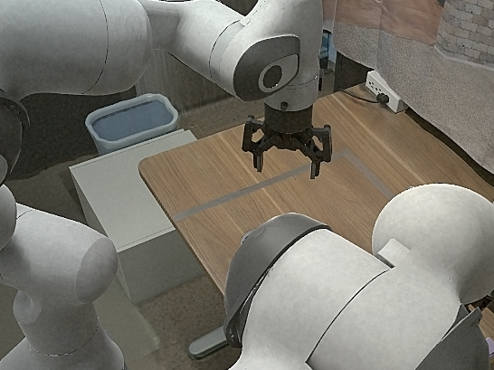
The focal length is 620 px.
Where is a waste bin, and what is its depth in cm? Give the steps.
Pixel: (158, 121)
Edge pixels: (90, 135), (173, 108)
Apparent span = sqrt((173 - 90)**2 + (135 - 108)**2) = 87 px
True span ~ 33.9 cm
Depth = focal length * true span / apparent span = 620 * 33.9 / 87 = 241.6 cm
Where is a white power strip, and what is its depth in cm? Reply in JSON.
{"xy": [374, 87], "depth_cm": 168.8}
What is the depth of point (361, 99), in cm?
167.4
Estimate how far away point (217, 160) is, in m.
1.498
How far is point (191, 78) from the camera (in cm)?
281.4
